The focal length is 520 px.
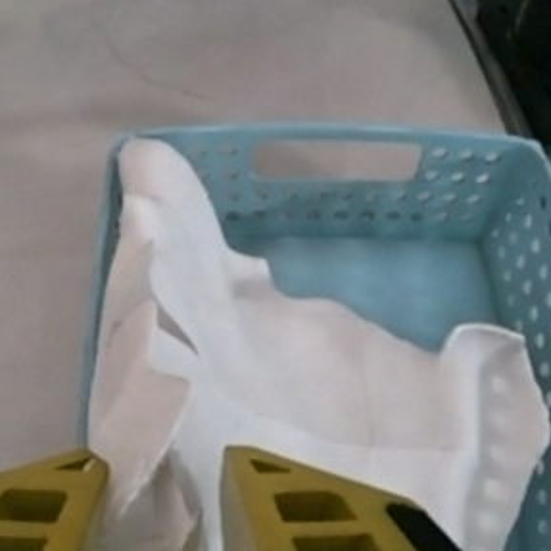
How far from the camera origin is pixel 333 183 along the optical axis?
267 mm

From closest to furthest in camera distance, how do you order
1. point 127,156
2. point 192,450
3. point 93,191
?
1. point 192,450
2. point 127,156
3. point 93,191

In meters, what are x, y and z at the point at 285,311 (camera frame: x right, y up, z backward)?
(0.004, -0.016, -0.226)

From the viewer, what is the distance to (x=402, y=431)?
0.189 metres

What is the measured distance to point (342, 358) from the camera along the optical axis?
8.32 inches

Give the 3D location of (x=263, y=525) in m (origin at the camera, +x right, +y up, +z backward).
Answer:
(-0.001, -0.032, -0.061)

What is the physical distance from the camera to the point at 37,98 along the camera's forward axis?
36.9 cm

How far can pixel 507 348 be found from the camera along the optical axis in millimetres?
209

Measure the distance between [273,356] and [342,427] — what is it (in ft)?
0.128

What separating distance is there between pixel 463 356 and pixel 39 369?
21.6cm

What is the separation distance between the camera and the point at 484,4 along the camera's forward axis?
0.416 meters

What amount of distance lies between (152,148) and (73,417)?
14.6 centimetres

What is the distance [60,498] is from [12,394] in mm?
222

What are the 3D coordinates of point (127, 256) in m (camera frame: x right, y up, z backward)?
(-0.043, 0.006, -0.148)

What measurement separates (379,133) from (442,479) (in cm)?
15.3

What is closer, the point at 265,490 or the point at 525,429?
the point at 265,490

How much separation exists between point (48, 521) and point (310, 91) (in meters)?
0.357

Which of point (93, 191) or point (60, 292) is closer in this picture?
point (60, 292)

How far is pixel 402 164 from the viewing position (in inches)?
13.46

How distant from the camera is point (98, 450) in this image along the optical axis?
7.9 centimetres

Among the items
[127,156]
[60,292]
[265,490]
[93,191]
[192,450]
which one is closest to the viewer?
[265,490]

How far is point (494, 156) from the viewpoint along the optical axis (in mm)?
353
